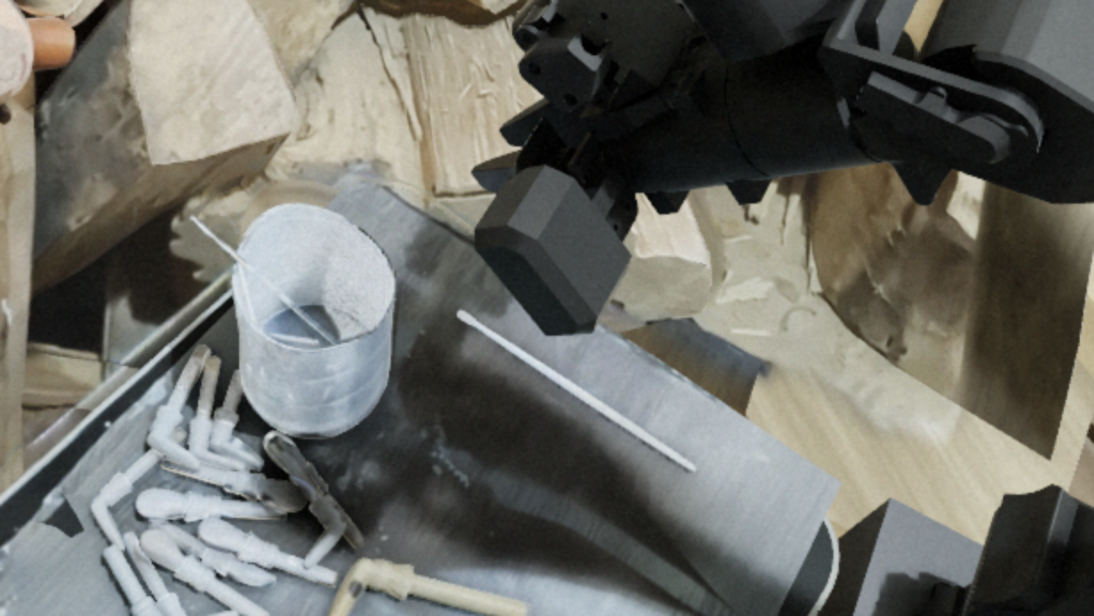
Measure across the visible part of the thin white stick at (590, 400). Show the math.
Physical span ~ 16.8 cm
Opposite edges: (458, 312), (695, 470)
Apparent span = sqrt((695 - 458)**2 + (470 - 312)**2) = 285 px
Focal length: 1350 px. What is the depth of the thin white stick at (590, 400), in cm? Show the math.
Distance = focal length * physical span / apparent span = 1350 * 16.8 / 285 = 79.6 cm
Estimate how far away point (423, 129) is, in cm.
94.1
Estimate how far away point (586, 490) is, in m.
0.778
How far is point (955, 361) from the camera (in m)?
1.061
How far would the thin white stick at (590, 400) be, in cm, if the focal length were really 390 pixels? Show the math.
Distance = focal length * physical span / apparent span = 390 * 16.8 / 285 = 23.0 cm
